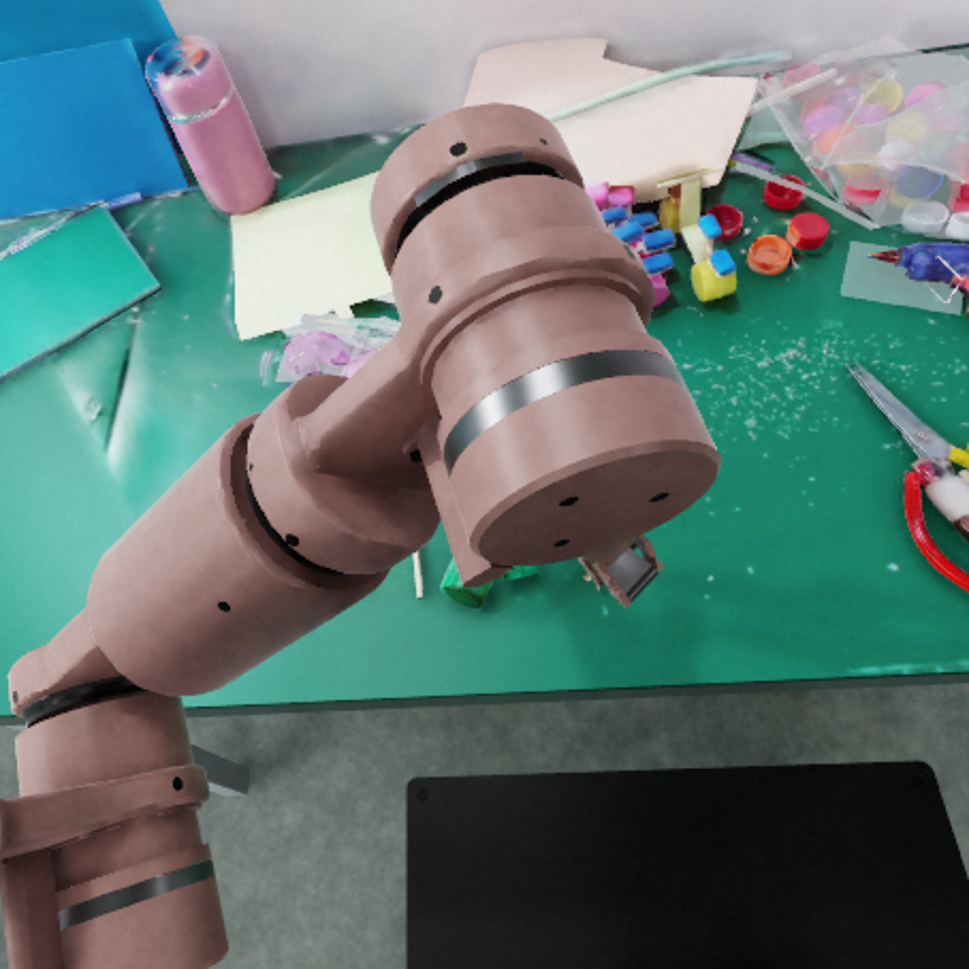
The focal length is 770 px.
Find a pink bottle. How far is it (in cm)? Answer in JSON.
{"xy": [244, 176], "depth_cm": 75.3}
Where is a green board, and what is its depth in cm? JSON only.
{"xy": [16, 314], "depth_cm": 75.5}
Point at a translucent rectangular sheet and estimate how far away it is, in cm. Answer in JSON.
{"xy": [888, 276], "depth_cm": 62.5}
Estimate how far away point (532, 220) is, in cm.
16.7
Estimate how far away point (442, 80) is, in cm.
77.2
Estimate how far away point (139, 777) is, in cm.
28.8
